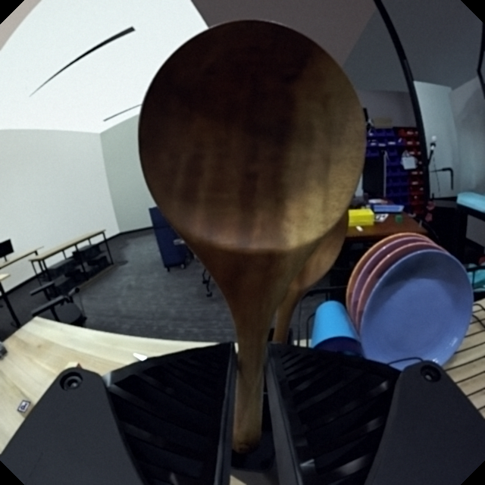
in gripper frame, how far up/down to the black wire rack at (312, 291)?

10.3 cm down

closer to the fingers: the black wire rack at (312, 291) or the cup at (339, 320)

the cup

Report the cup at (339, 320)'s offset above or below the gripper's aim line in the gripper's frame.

10.8 cm down

